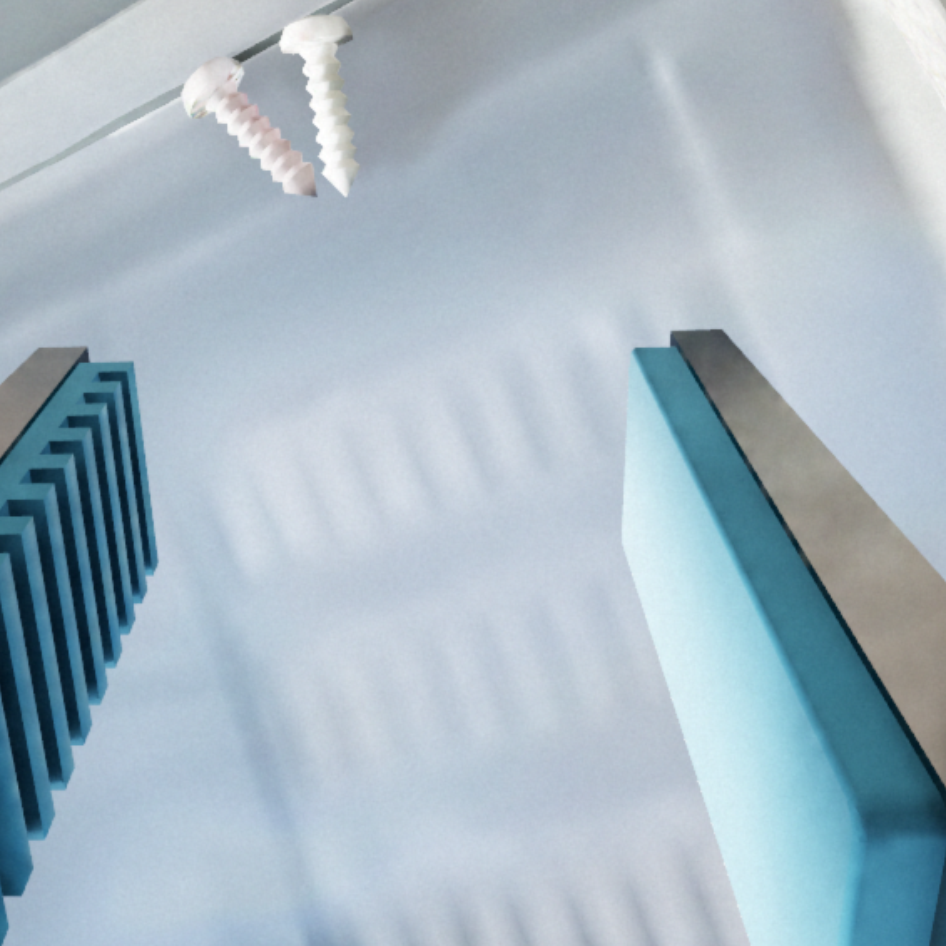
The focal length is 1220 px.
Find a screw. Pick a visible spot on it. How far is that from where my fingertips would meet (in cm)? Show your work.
Where the fingertips would meet: pixel (379, 452), depth ~ 8.9 cm
Screw: pixel (214, 77), depth ~ 12.3 cm
Ahead = object depth - fingertip depth = 12.3 - 8.9 = 3.4 cm
Right of the fingertips ~ -1.7 cm
Down from the fingertips ~ -3.7 cm
Distance = sqrt(ahead**2 + right**2 + down**2) = sqrt(3.4**2 + (-1.7)**2 + (-3.7)**2) = 5.3 cm
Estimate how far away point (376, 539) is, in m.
0.130
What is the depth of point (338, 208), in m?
0.127
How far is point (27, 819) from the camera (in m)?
0.063
